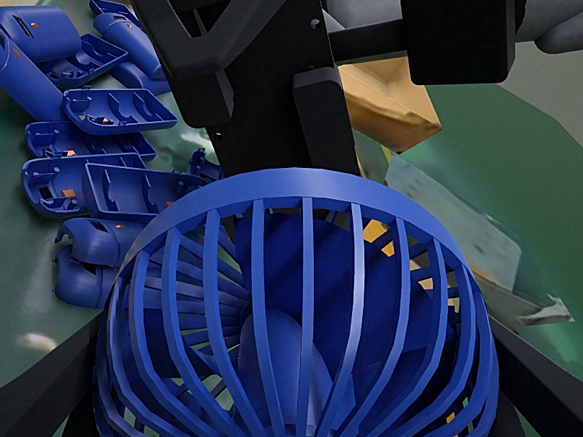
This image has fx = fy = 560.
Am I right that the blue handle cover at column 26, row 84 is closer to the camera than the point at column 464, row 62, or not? No.
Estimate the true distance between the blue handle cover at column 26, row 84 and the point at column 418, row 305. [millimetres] It's about 349 mm.
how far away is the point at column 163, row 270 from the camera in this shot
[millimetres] It's about 97 mm away.
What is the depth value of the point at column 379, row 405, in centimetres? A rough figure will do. 12 cm.
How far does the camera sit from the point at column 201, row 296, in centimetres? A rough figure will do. The depth is 13 cm.
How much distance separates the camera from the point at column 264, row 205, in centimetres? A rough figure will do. Roughly 10 cm.
